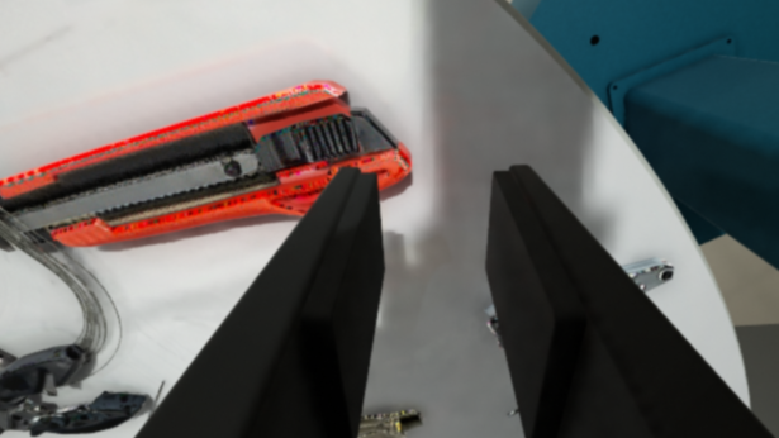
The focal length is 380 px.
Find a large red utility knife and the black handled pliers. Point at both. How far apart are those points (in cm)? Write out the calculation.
Large red utility knife: pixel (219, 166), depth ≈ 12.7 cm
Black handled pliers: pixel (53, 361), depth ≈ 17.1 cm
Offset across the image ≈ 12.5 cm
Depth offset = 17.1 − 12.7 = 4.4 cm
Straight-line distance = √(offset across the image² + depth offset²) = √(12.5² + 4.4²) = 13.3 cm
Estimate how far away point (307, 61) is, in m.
0.121
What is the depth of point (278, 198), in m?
0.130
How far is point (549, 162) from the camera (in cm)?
13.8
